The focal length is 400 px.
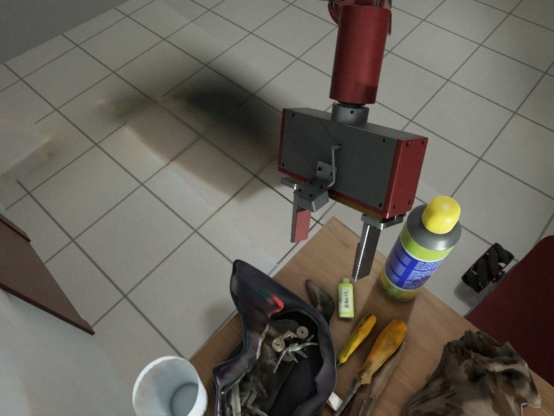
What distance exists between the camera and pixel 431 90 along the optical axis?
1988mm

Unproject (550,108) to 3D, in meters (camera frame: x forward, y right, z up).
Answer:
(1.882, 1.296, 0.472)

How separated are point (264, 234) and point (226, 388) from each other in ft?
3.490

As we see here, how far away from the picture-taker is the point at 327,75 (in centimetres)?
208.5

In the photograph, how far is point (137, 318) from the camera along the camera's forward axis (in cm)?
146.5

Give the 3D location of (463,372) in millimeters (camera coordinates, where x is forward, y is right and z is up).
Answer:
(496, 232, -204)

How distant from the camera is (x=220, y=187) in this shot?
68.84 inches

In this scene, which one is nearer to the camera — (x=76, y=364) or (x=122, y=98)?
(x=76, y=364)

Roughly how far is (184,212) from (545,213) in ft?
4.785

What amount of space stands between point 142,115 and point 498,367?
189.8 centimetres

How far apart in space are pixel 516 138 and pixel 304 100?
0.986 meters

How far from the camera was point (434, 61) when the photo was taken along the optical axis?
2.099 metres

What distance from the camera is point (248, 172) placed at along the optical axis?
178.3 centimetres

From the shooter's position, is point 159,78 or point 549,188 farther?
point 159,78

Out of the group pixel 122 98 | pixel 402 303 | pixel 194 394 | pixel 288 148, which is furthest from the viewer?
pixel 122 98

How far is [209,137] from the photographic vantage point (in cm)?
190.4

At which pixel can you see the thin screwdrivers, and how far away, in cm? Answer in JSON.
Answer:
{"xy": [388, 368], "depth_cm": 58.1}

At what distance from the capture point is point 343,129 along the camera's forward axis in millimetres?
392
